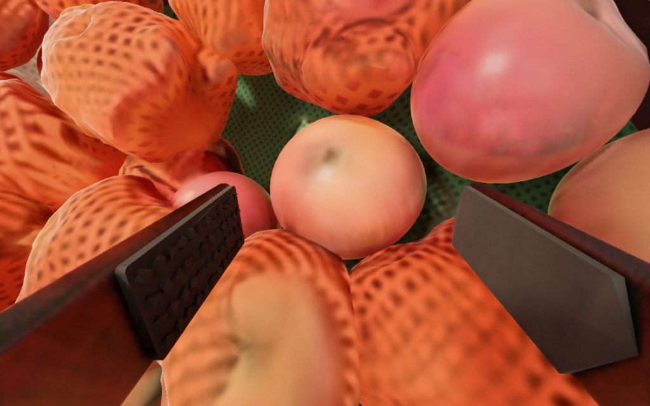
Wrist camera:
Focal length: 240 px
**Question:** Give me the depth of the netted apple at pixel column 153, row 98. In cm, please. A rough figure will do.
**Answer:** 12

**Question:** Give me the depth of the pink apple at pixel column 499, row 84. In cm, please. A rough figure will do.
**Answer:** 7

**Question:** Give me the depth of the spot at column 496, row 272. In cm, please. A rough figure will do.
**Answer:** 7

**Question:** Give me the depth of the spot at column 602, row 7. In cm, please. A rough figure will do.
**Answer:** 8

